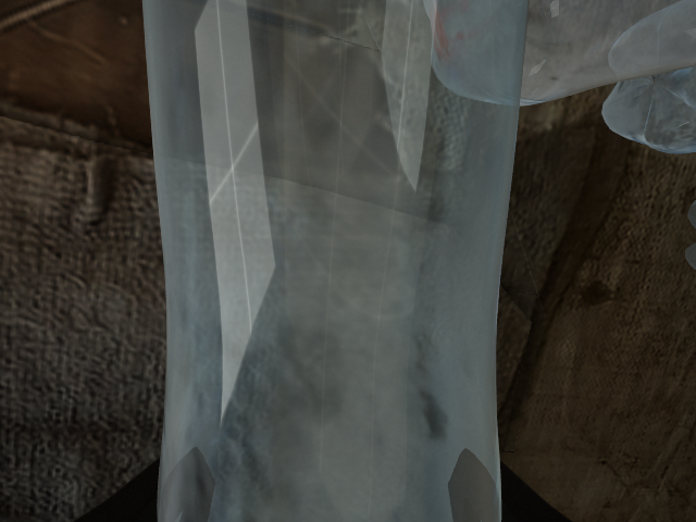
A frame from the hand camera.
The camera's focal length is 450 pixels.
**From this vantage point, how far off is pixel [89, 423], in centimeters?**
20.0 cm.

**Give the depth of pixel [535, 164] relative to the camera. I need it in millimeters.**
218 mm.

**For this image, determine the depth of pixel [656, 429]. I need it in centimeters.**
28.1 cm.

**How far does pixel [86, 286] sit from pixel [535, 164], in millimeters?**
211 mm.

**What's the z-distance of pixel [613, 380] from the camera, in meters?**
0.263 m.

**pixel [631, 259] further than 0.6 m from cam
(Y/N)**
N.

